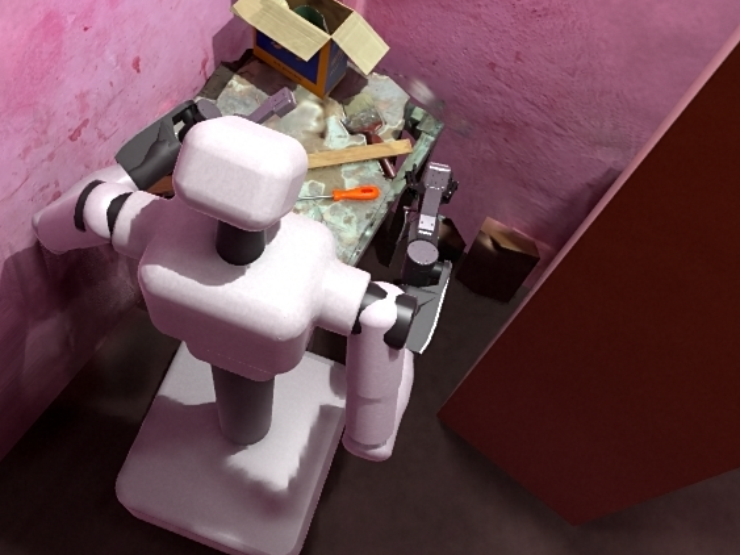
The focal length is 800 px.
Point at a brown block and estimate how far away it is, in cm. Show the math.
Pixel: (488, 275)
Endpoints: (470, 248), (525, 278)
Size in the image = sqrt((525 - 470)**2 + (278 - 248)**2) = 63 px
True size ~ 18.3 cm
Distance from the camera = focal length * true size / size in the image = 800 * 18.3 / 63 = 232.4 cm
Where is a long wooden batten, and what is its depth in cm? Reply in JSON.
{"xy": [401, 150], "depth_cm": 184.6}
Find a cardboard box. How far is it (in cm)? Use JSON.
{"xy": [285, 38], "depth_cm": 170.6}
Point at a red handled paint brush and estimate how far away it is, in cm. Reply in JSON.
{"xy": [366, 126], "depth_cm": 187.9}
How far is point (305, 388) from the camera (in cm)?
207.1
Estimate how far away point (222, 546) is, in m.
1.91
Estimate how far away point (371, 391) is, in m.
1.22
